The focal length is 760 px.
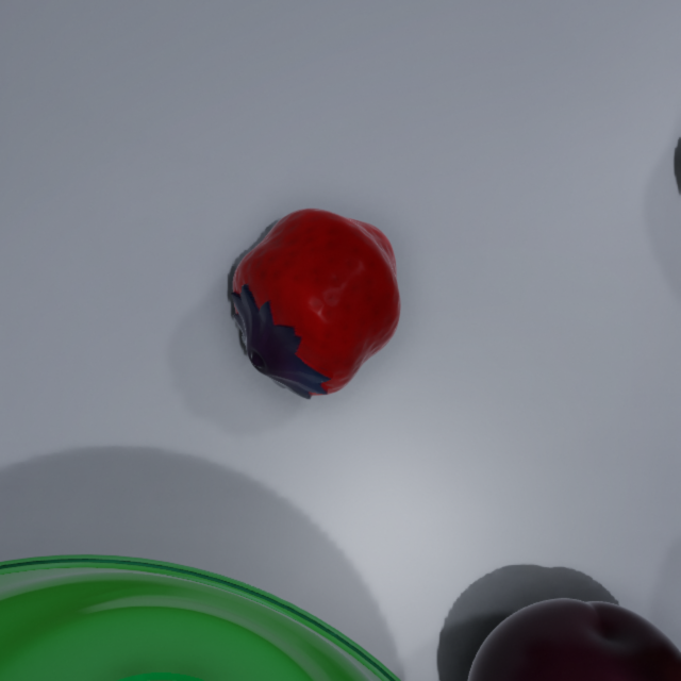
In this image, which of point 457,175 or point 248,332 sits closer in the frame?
point 248,332

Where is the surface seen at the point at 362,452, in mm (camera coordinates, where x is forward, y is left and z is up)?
(211, -6, -31)

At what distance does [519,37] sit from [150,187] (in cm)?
11.6

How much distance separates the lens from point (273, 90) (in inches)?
8.63

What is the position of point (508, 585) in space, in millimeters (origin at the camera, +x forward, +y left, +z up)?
(210, -46, -67)

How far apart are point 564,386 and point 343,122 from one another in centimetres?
9.8

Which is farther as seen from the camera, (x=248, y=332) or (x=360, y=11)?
(x=360, y=11)

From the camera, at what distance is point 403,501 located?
0.210 m

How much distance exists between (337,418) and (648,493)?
3.54 inches

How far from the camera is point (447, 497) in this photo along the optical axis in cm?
21.1

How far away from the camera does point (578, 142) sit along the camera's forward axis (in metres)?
0.223

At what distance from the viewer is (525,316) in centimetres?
21.7

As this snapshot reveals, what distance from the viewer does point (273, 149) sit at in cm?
21.8

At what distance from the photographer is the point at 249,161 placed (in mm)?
217

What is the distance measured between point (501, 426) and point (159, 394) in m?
0.095

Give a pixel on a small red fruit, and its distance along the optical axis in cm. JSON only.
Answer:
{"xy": [299, 315], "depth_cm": 16.8}

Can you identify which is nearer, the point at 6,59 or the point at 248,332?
the point at 248,332

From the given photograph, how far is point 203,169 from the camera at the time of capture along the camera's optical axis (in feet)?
0.708
